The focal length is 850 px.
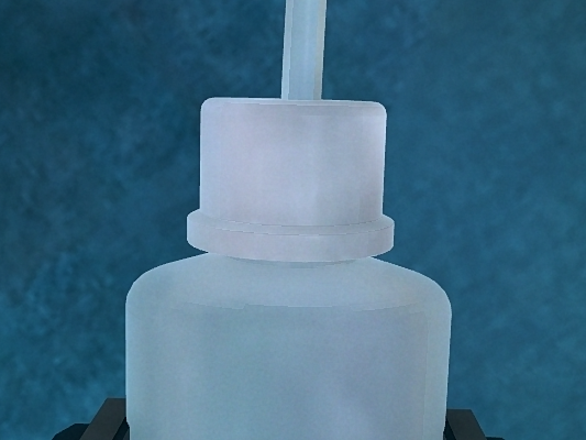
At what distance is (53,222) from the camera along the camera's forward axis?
0.34 meters

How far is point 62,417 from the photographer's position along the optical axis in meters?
0.35

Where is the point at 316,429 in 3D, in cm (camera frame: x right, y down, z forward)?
(0.3, 3.0, 12.2)

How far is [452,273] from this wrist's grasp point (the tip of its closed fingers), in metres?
0.20

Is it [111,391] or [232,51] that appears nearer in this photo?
[232,51]

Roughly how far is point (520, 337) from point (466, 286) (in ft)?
0.10

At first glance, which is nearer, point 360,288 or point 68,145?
point 360,288

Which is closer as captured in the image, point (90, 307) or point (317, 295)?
point (317, 295)

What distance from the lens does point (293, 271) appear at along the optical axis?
0.13 meters

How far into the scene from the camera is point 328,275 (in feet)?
0.42

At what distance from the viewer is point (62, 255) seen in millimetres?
342

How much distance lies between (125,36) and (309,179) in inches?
8.85

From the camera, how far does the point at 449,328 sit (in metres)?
0.14

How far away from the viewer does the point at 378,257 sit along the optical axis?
0.34 m

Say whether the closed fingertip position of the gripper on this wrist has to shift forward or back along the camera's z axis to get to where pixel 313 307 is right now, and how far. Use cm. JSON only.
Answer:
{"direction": "back", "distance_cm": 2.9}

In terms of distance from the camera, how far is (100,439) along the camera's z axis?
132 mm

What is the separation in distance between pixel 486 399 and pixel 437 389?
8.98 inches

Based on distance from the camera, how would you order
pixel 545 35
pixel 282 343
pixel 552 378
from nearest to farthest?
1. pixel 282 343
2. pixel 545 35
3. pixel 552 378

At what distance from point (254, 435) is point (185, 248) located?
8.75 inches

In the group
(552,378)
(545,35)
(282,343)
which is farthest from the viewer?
(552,378)

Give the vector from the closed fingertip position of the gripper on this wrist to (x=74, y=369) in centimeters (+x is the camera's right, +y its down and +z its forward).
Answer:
(-8.9, 1.8, 19.9)

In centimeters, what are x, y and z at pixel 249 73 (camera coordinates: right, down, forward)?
(-1.7, -5.7, 33.0)

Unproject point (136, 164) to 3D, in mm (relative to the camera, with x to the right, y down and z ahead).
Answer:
(-62, -22, 336)

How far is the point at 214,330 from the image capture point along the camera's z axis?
0.12 meters

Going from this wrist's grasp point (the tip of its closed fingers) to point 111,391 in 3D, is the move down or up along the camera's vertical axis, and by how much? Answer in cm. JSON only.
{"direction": "down", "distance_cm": 2.8}

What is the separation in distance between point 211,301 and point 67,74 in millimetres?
231

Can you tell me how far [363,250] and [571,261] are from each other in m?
0.23
